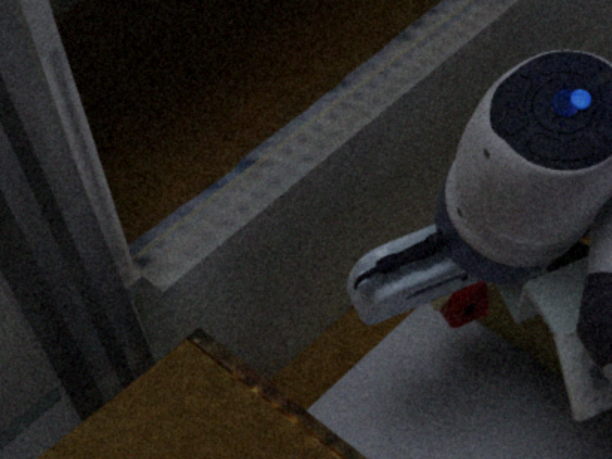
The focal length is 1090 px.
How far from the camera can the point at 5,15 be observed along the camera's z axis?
2.062 feet

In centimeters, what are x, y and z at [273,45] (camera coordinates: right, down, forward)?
(-3.1, -17.7, 105.2)

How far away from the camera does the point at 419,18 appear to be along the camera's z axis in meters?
1.059

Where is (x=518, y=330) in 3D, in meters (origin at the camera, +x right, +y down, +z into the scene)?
(0.183, 0.087, 0.931)

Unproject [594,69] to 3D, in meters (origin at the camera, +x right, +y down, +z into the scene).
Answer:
(0.148, -0.082, 0.555)

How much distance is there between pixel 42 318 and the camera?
772 millimetres

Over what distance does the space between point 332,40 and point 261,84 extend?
0.088 metres

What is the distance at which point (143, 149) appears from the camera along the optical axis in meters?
0.970

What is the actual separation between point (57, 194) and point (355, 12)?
450 mm

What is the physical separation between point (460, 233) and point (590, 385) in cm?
12.3

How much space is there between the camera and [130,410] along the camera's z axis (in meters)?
0.834

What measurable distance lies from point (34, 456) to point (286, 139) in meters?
0.575

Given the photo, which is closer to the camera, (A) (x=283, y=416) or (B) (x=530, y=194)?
(B) (x=530, y=194)

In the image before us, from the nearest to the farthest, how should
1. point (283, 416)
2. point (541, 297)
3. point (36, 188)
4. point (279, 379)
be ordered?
1. point (541, 297)
2. point (36, 188)
3. point (283, 416)
4. point (279, 379)

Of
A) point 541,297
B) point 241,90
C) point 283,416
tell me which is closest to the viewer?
point 541,297

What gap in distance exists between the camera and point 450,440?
0.899 m

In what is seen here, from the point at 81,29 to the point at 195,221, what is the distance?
0.999ft

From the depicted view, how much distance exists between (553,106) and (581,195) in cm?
5.1

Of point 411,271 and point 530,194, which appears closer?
point 530,194

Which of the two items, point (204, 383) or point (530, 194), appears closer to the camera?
point (530, 194)

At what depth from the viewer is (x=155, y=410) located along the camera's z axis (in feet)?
2.726

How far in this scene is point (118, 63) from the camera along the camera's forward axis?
3.465 feet

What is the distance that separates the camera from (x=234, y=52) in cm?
105.0
